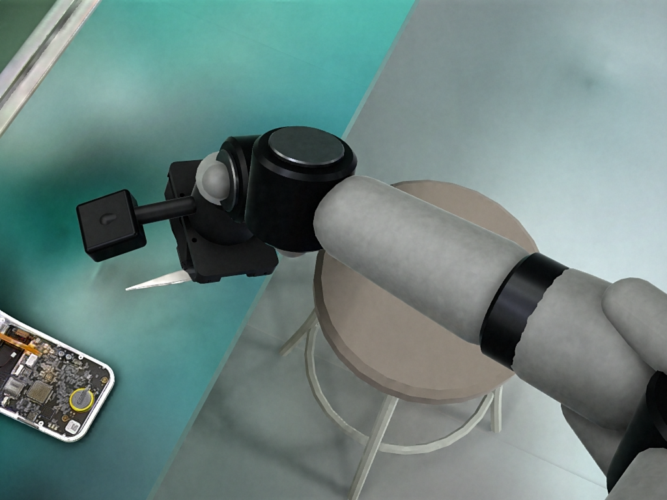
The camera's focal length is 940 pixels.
Judging by eye, the surface at [268, 116] is 95.1 centimeters from the camera.
Checking the surface at [98, 422] against the surface at [509, 436], the one with less depth is the surface at [98, 422].
The surface at [561, 336] and the surface at [509, 436] are 114.1 centimeters apart.
The distance between the camera and the surface at [561, 336] comes out to 47.0 centimeters.
Seen from the camera, the surface at [40, 451] lies at a depth of 79.2 centimeters.
The surface at [417, 33] lies at roughly 191.3 centimeters from the camera.
